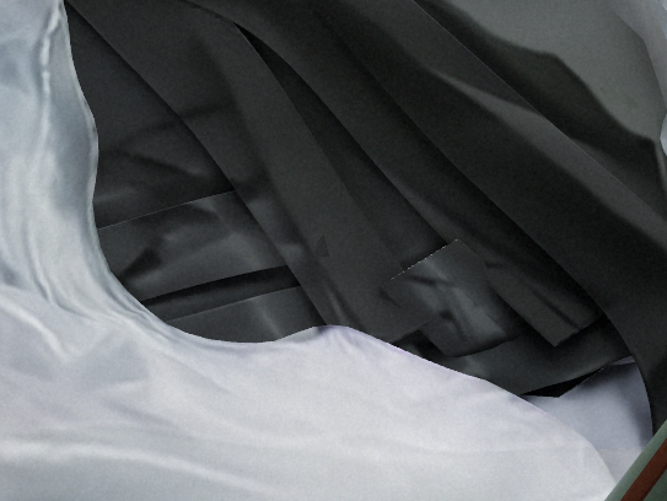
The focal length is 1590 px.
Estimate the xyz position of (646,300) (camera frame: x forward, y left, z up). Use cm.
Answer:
(51.1, -10.1, -1.6)

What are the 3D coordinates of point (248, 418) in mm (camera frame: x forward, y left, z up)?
(454, 24, -48)

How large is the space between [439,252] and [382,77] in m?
0.066

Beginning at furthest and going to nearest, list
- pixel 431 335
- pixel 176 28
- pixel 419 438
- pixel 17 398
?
1. pixel 176 28
2. pixel 431 335
3. pixel 419 438
4. pixel 17 398

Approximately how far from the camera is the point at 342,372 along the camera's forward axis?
474 mm

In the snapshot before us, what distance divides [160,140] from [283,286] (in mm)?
72

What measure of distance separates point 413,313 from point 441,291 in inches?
0.48

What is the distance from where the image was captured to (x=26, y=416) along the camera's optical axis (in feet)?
1.424

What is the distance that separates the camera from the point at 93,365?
17.26 inches

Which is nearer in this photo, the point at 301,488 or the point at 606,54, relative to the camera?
the point at 301,488

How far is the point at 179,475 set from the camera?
44.0cm

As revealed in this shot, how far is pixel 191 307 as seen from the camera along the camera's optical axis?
0.537 metres

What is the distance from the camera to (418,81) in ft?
1.805

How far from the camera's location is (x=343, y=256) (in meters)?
0.540

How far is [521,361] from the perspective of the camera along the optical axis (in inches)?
20.92

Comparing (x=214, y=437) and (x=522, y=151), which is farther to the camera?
(x=522, y=151)

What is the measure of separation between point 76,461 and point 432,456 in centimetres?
10.9
